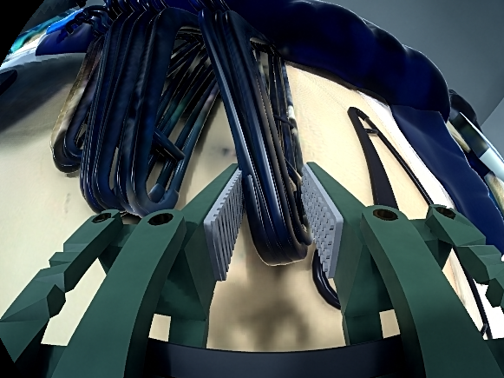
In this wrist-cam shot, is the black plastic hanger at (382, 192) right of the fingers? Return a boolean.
True
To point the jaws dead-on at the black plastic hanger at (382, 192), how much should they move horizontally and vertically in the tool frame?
Move 9.3 cm right and 2.1 cm down.
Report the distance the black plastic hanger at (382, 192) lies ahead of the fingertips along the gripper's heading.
Something like 4.3 cm.
